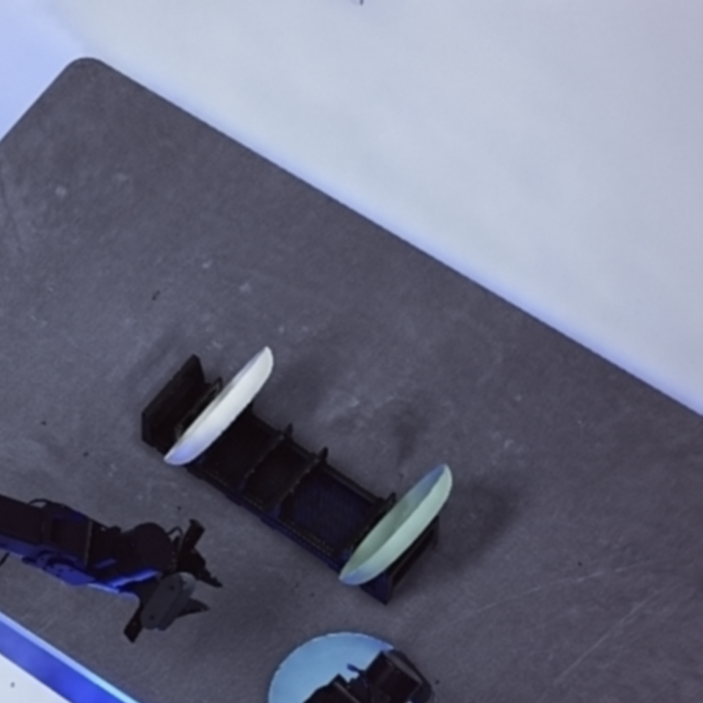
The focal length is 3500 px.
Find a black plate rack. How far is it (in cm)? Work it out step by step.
Pixel: (298, 479)
Opposite edges: (263, 522), (310, 452)
Span in the image = √((310 - 263)² + (522 - 452)²) = 84 px
Physical span ≈ 11.5 cm
Depth = focal length × physical span / span in the image = 3500 × 11.5 / 84 = 479.2 cm
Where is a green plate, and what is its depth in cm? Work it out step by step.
Pixel: (432, 490)
Opposite edges: (345, 582), (451, 475)
Span in the image = √((451 - 345)² + (582 - 475)²) = 151 px
Physical span ≈ 18.9 cm
Depth = focal length × physical span / span in the image = 3500 × 18.9 / 151 = 438.1 cm
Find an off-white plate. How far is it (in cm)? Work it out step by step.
Pixel: (236, 394)
Opposite edges: (174, 464), (272, 356)
Span in the image = √((272 - 174)² + (464 - 356)²) = 146 px
Physical span ≈ 18.7 cm
Depth = focal length × physical span / span in the image = 3500 × 18.7 / 146 = 448.3 cm
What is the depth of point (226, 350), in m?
4.684
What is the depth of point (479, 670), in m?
4.453
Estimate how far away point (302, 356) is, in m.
4.676
